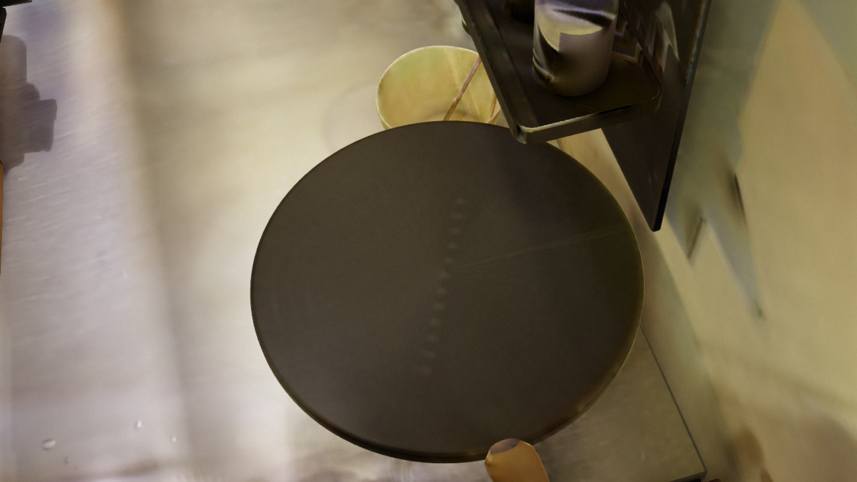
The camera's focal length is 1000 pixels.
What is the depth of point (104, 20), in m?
1.119
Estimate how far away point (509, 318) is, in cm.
73.8
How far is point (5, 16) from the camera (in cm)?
97.6
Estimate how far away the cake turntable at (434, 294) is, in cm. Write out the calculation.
Real size ≈ 29.6 cm
Endpoints: (260, 347), (634, 235)
Size in pixels = √((634 − 260)² + (347 − 235)²) = 390 px
Depth = focal length × real size ÷ size in pixels = 1000 × 29.6 ÷ 390 = 75.9 cm
